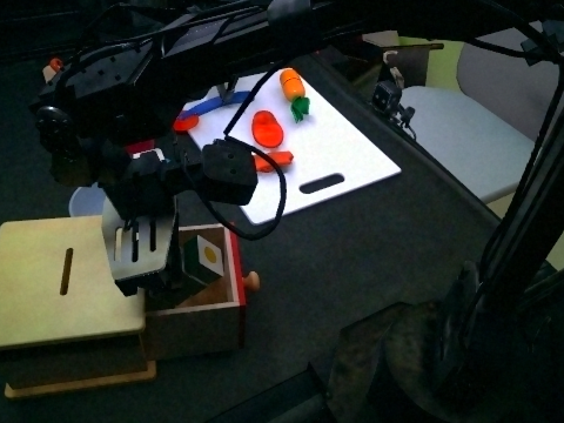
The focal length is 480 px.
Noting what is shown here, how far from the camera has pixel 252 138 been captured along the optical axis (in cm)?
82.2

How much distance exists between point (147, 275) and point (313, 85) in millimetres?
677

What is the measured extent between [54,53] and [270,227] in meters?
0.788

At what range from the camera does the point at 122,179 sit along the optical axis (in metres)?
0.387

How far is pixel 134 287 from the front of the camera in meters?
0.398

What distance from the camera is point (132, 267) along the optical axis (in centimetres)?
38.7

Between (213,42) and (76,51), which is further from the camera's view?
(76,51)

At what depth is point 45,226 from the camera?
1.700 ft

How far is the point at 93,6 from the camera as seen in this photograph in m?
1.039

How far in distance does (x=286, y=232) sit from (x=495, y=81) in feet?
3.016

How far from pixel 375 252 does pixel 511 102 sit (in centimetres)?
84.1

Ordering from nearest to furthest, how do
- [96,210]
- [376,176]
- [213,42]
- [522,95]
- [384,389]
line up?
1. [213,42]
2. [384,389]
3. [96,210]
4. [376,176]
5. [522,95]

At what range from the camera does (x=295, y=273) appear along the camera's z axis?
0.636m

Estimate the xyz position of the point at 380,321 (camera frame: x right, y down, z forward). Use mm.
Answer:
(112, 126, 552)

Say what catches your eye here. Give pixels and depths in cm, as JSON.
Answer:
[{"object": "orange toy carrot", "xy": [295, 89], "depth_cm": 87.2}]

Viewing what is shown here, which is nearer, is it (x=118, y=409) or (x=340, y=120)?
(x=118, y=409)

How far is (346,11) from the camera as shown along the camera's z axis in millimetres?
232

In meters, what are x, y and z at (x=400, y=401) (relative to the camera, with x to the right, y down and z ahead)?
(0.105, 0.169, 0.430)
